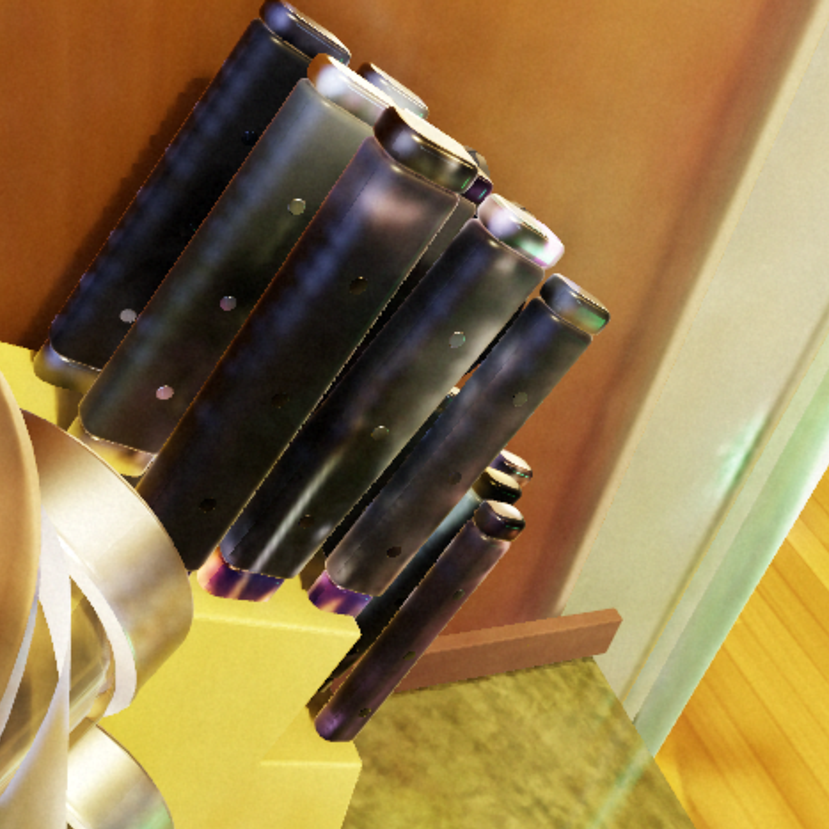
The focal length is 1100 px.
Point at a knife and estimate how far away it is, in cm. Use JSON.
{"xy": [576, 313], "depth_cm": 25.4}
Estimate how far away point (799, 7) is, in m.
0.363
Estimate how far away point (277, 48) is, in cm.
26.8
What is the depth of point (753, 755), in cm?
182.1
